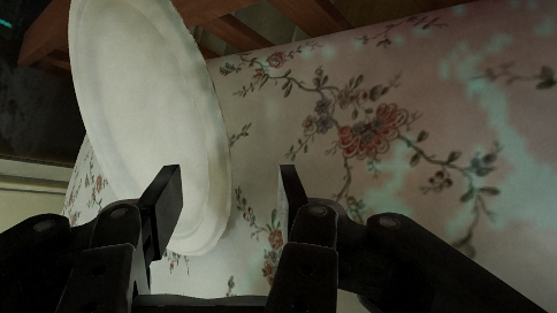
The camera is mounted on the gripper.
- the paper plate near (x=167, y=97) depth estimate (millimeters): 220
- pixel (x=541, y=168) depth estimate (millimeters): 143
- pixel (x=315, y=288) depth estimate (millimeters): 56
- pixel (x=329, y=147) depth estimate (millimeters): 207
